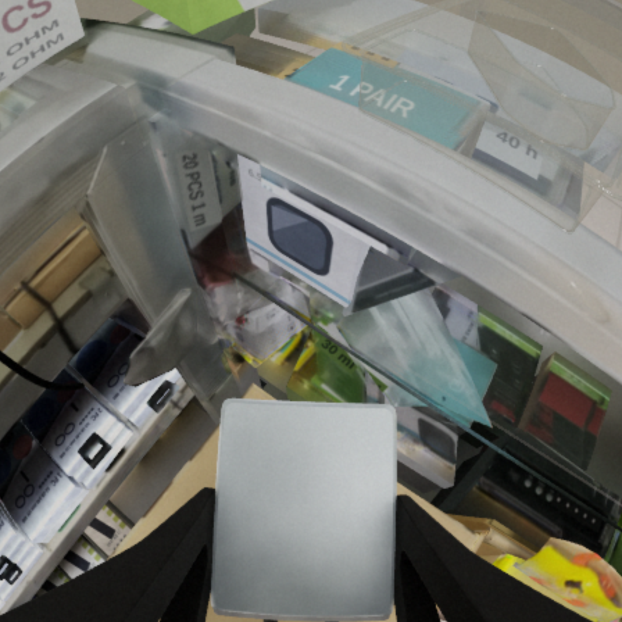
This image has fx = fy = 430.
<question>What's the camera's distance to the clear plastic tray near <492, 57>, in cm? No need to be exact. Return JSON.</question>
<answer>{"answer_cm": 14}</answer>
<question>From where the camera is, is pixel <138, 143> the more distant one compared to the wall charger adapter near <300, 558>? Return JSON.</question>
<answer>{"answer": true}</answer>
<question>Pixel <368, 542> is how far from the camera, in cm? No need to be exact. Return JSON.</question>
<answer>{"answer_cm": 9}</answer>
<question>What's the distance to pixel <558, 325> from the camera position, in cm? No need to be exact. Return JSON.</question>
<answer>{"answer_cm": 13}</answer>
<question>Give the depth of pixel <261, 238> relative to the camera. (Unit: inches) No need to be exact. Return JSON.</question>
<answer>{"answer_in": 13}</answer>
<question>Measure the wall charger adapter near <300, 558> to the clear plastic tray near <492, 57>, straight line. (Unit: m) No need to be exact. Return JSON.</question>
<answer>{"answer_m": 0.18}</answer>
